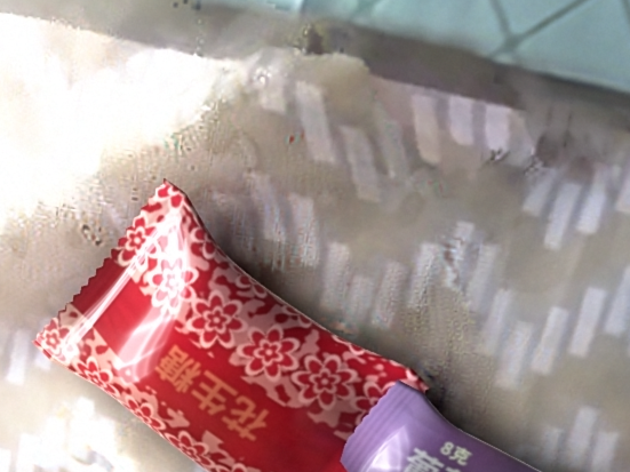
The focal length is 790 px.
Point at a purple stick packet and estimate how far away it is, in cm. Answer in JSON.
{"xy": [424, 449], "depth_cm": 17.5}
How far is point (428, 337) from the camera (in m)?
0.184
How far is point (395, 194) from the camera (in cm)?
18.1
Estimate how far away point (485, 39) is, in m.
0.175
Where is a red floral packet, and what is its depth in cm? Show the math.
Pixel: (312, 390)
Opposite edges: (103, 261), (341, 454)
Apparent size = sqrt((341 - 103)^2 + (454 - 261)^2) = 306 px
Real size ≈ 7.0 cm
Distance = focal length * real size / apparent size = 790 * 7.0 / 306 = 18.1 cm
